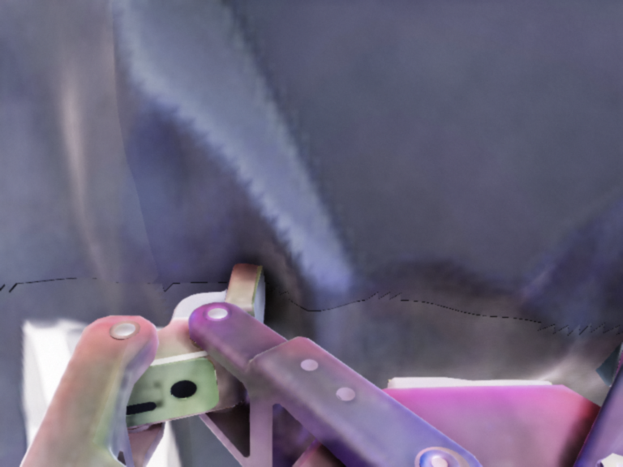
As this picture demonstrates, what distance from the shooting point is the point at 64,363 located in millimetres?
160

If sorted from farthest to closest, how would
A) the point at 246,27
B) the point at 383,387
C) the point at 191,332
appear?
the point at 383,387 > the point at 246,27 > the point at 191,332

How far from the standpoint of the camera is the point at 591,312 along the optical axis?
0.12m

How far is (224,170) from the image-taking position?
0.401ft

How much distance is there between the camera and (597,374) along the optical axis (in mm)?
141

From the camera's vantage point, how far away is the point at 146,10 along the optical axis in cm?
11.9

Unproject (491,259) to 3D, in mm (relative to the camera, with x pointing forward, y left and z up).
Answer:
(117, -39, -6)

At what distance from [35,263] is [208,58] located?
0.07m

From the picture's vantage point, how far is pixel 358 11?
121mm

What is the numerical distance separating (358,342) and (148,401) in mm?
59

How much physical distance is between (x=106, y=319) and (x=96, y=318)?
0.158 feet

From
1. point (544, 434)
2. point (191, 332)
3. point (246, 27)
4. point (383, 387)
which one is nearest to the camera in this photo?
point (544, 434)

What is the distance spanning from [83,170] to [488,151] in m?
0.09

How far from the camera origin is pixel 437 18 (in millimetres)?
113

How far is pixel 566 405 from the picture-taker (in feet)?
0.31

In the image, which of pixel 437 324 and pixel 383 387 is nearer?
pixel 437 324

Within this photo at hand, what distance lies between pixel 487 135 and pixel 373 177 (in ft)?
0.09

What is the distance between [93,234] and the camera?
13.6 cm

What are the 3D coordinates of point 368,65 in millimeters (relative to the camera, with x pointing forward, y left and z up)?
(122, -13, 38)

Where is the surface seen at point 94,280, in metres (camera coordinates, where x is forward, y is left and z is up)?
(0.149, 0.060, -0.013)

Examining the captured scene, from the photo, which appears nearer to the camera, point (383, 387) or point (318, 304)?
point (318, 304)

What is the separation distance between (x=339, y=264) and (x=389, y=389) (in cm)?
4.1

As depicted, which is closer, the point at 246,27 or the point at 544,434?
the point at 544,434
